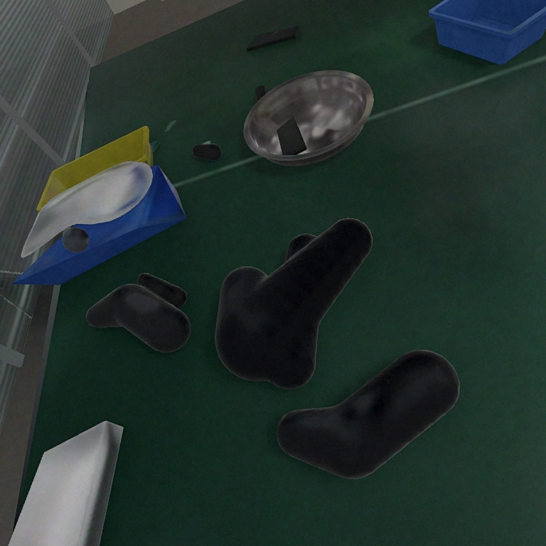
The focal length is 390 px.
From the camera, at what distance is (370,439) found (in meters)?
0.286

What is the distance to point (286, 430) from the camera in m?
0.329

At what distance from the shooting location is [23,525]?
14.27 inches

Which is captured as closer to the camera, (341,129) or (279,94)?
(341,129)

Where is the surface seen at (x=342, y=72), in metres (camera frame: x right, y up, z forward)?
(0.103, 0.297, 0.583)

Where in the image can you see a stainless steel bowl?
(323, 105)

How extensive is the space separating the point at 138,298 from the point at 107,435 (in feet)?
0.471

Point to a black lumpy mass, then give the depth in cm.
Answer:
(252, 308), 36.5 cm

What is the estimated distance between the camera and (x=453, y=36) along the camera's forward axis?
0.570m

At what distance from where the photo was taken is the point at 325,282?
384mm

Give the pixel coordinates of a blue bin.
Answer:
(163, 202)

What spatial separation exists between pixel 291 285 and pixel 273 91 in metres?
0.380

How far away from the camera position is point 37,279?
1.803 feet

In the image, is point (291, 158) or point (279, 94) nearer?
point (291, 158)

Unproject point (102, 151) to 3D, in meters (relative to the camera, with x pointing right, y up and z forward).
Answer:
(-0.290, 0.207, 0.669)

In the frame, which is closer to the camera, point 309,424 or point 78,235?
point 309,424

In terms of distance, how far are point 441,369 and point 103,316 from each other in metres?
0.370

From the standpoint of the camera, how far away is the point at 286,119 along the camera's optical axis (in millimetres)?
618

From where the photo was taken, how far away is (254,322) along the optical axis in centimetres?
35.7

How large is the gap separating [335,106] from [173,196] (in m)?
0.281
